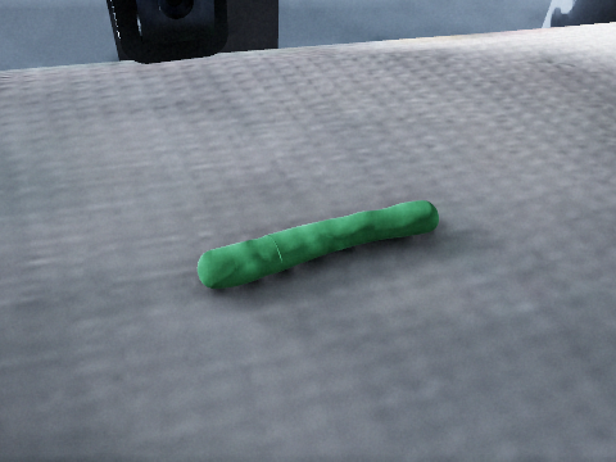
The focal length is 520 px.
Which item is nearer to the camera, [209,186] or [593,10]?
[209,186]

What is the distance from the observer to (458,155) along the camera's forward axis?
23.3 cm

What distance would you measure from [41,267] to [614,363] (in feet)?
0.609

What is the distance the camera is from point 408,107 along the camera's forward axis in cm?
26.0

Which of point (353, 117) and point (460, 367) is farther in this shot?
point (353, 117)

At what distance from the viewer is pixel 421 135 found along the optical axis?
24.3 cm

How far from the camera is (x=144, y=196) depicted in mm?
203

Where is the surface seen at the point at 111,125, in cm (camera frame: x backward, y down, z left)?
(-23.6, -4.8, 9.0)

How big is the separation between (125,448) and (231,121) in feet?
0.504

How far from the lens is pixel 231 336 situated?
6.29 inches

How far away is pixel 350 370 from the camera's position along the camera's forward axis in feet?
0.505

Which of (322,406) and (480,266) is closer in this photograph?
(322,406)

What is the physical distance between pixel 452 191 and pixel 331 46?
0.141 m

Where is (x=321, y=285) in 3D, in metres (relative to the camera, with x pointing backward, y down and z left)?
(-0.176, 0.018, -0.005)

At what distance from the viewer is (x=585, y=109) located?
267mm

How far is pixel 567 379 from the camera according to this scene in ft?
0.511

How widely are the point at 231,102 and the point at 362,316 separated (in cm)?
13.7
